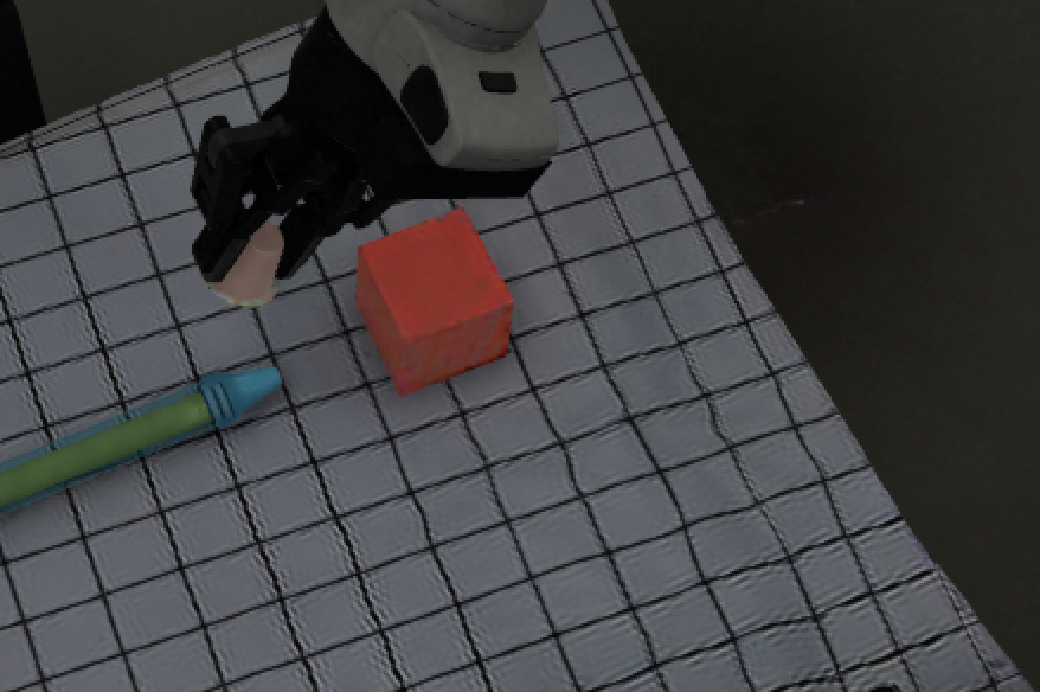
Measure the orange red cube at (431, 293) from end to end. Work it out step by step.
Real size ≈ 9.6 cm
Opposite edges: (405, 228), (463, 373)
Apparent size = √((463 - 405)² + (373 - 228)²) = 156 px
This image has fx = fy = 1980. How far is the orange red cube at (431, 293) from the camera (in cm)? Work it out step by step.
Depth = focal length · real size / apparent size = 1980 · 9.6 / 156 = 121.8 cm
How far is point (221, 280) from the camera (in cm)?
101.0
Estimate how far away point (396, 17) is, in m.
0.855
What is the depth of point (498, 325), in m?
1.171
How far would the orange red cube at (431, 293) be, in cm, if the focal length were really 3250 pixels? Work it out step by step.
Depth = focal length · real size / apparent size = 3250 · 9.6 / 156 = 200.0 cm
